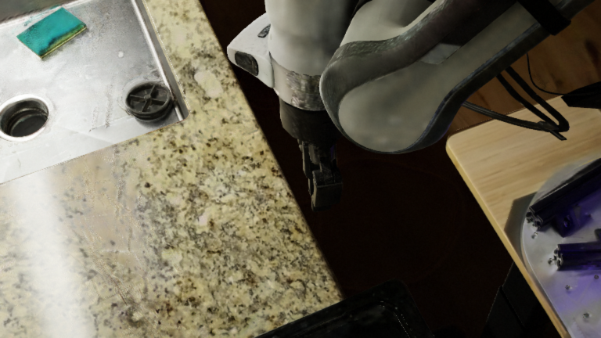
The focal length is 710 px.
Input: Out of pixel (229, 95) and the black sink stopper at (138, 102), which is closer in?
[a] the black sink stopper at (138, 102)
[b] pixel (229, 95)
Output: [b] pixel (229, 95)
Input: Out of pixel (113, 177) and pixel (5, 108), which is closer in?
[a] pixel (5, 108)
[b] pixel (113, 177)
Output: [b] pixel (113, 177)
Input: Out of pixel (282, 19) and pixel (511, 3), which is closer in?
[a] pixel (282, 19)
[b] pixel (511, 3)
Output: [b] pixel (511, 3)
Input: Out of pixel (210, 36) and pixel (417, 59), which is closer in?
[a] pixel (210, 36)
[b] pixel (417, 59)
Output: [b] pixel (417, 59)
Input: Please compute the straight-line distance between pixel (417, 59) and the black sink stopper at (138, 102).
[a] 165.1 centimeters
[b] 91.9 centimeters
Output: [b] 91.9 centimeters
